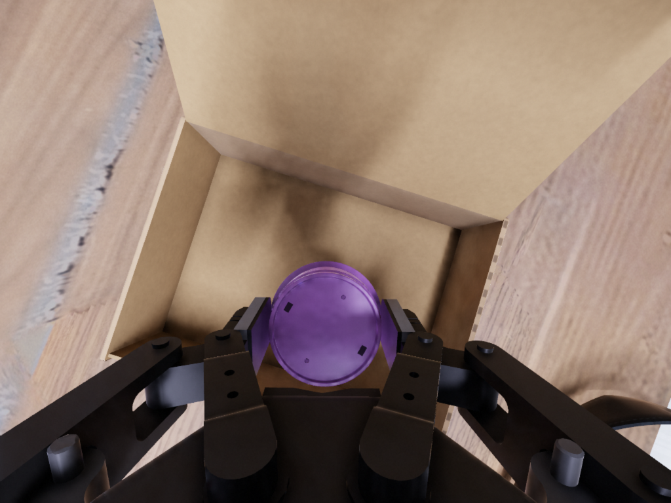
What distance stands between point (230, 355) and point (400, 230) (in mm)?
176

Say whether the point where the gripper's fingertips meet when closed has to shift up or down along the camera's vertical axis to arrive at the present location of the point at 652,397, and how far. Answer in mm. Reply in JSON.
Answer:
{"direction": "down", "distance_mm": 79}

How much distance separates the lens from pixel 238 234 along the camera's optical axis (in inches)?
9.28

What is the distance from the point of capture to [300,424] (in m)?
0.071

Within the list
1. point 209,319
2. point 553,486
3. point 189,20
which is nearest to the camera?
point 553,486

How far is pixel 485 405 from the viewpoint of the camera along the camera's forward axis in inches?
3.94

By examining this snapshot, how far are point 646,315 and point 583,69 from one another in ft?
0.748

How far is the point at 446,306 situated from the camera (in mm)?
223

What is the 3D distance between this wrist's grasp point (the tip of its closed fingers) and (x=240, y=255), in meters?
0.112

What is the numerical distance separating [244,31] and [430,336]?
144mm

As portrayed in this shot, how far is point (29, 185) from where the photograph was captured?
237 mm

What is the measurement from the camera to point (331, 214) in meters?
0.237

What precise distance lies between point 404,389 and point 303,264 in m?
0.168

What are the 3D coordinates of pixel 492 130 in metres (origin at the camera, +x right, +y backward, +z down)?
(0.071, -0.140, -0.054)

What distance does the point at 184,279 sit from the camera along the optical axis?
0.234 m

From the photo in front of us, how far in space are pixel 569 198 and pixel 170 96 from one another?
0.320m

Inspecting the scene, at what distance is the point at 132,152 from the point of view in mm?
239

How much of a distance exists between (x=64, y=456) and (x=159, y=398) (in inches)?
1.46

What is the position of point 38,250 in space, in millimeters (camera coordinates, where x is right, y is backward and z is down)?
(-225, -236, -1)

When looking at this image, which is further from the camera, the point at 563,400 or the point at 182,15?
the point at 182,15

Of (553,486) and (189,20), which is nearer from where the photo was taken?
(553,486)

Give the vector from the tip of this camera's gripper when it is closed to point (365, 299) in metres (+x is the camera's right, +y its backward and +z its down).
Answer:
(0.017, 0.018, -0.012)

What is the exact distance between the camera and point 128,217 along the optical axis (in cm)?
23.7

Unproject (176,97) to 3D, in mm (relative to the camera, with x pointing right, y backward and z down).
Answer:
(-123, -241, -119)

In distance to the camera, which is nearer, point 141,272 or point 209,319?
point 141,272

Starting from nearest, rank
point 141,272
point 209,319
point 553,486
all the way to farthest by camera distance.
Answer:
point 553,486
point 141,272
point 209,319

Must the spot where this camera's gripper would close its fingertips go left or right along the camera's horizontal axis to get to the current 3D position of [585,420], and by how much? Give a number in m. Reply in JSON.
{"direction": "right", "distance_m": 0.062}
